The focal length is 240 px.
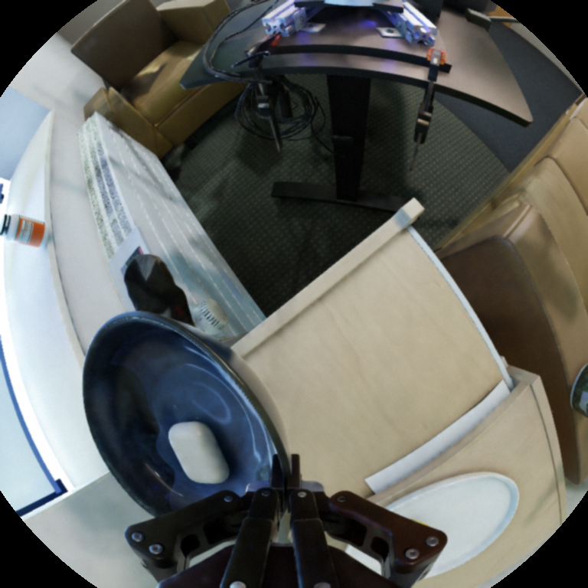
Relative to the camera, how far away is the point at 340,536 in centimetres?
7.4

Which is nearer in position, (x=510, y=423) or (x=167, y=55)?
(x=510, y=423)

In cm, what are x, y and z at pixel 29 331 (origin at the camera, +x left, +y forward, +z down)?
(56.1, 29.1, 7.9)

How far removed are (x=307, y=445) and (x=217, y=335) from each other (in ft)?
0.85

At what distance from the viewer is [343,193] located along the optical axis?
824mm

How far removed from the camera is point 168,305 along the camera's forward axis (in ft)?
1.22

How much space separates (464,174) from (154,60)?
174.8cm

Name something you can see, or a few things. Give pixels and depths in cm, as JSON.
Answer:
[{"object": "white earbud case", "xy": [203, 458], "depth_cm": 15.1}, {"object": "thermostat knob", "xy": [210, 308], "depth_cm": 40.8}]

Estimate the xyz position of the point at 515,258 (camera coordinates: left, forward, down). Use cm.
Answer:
(-29.2, 22.5, -4.7)

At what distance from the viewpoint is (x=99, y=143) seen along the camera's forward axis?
0.50m

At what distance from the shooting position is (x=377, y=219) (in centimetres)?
93.7

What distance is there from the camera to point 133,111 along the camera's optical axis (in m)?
0.68

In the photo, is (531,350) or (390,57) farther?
(531,350)

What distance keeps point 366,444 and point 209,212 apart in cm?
112.6

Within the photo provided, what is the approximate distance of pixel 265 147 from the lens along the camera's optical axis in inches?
41.14

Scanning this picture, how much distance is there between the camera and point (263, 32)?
240 mm

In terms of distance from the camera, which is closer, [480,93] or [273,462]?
[273,462]

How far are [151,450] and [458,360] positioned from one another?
1.138ft
